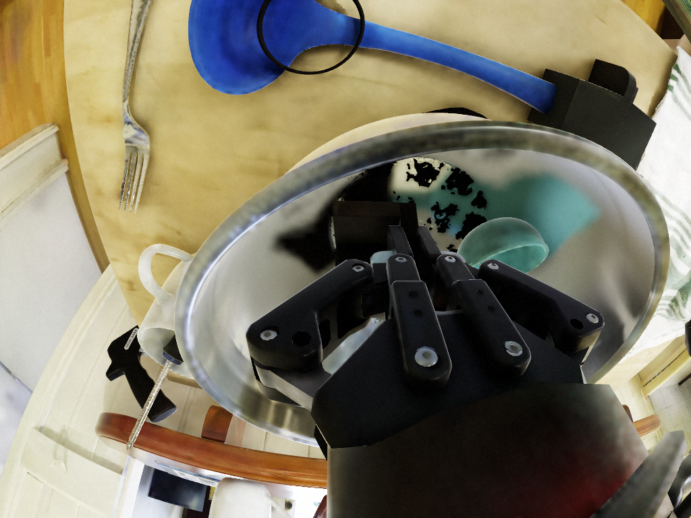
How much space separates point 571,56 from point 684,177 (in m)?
0.215

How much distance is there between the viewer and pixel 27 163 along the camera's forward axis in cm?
84.7

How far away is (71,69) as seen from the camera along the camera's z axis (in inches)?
5.90

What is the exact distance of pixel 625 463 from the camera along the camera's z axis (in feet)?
0.082

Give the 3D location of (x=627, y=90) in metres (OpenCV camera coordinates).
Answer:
(0.181, -0.108, 0.118)

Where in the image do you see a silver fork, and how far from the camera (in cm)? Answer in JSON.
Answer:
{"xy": [135, 135], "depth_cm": 19.3}

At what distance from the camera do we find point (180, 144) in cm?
20.5

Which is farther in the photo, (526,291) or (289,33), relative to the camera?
(289,33)

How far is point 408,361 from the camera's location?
0.073 m

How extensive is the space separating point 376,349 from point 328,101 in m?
0.166

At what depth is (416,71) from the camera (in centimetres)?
17.0

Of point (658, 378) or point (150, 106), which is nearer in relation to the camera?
point (150, 106)

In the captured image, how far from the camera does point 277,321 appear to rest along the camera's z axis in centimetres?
9.1

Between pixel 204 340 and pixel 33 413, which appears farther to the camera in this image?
pixel 33 413

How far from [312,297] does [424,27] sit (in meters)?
0.174

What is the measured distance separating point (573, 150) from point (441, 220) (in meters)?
0.177

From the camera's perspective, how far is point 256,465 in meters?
0.315

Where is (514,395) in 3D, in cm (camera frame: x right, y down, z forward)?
(2.7, 2.2, 4.1)
